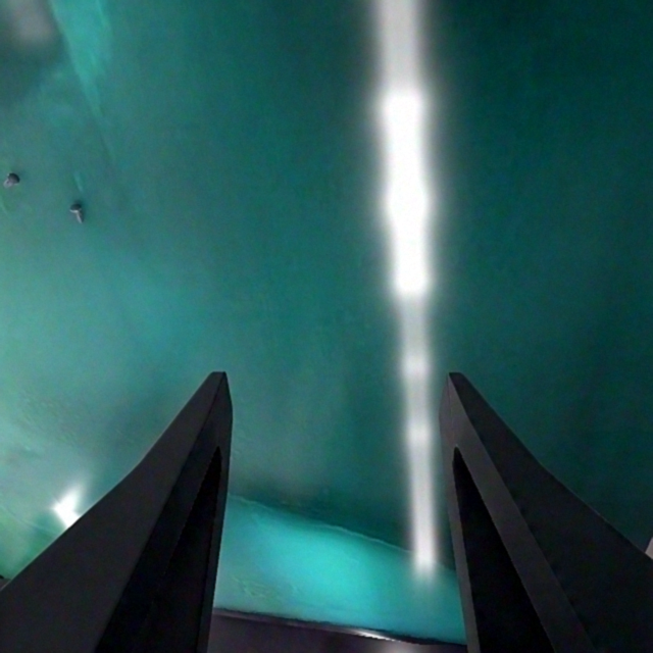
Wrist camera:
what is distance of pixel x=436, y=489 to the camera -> Depth: 27.4 centimetres.
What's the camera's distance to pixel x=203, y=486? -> Somewhere near 10.8 centimetres.
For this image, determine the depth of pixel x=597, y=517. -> 7.4 centimetres.
